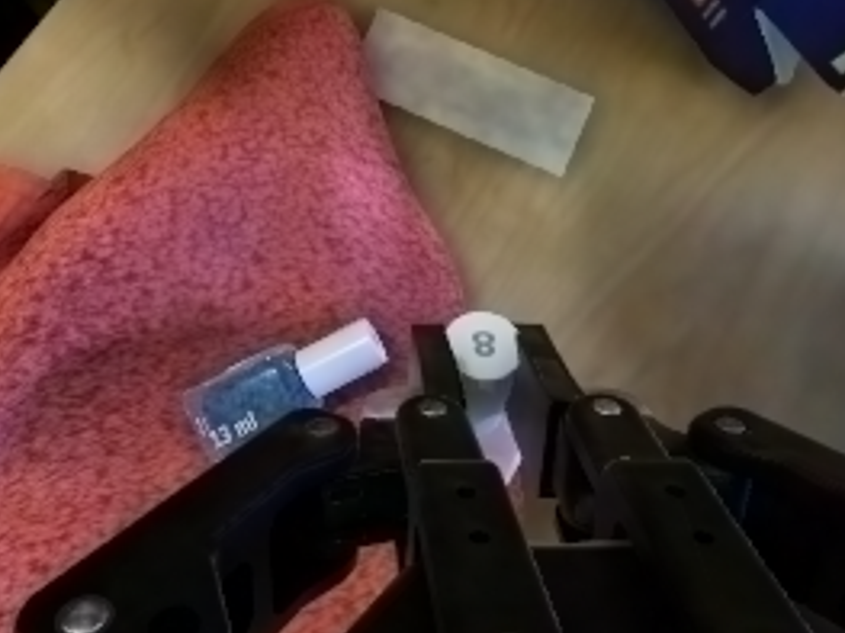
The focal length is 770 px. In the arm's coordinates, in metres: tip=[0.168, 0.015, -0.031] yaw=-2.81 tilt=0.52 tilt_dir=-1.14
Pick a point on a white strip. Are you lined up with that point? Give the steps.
White strip: at (477, 104)
Where the gripper would land: (471, 365)
Offset right in the picture ≈ 0.015 m
Offset up in the picture ≈ 0.111 m
Picture right, in the arm's axes = (cos(yaw), sin(yaw)) = (cos(-2.81), sin(-2.81)) = (-0.946, -0.326)
Picture up, in the arm's axes = (-sin(yaw), cos(yaw)) = (0.326, -0.946)
Move = offset right × picture right + offset up × picture up = 0.015 × (-0.946, -0.326) + 0.111 × (0.326, -0.946) = (0.022, -0.110) m
Goal = tip + move = (0.168, 0.015) + (0.022, -0.110) = (0.190, -0.095) m
Length of the move = √(0.022² + (-0.110)²) = 0.112 m
Lined up (within 0.02 m)? 0.112 ≥ 0.02, so no
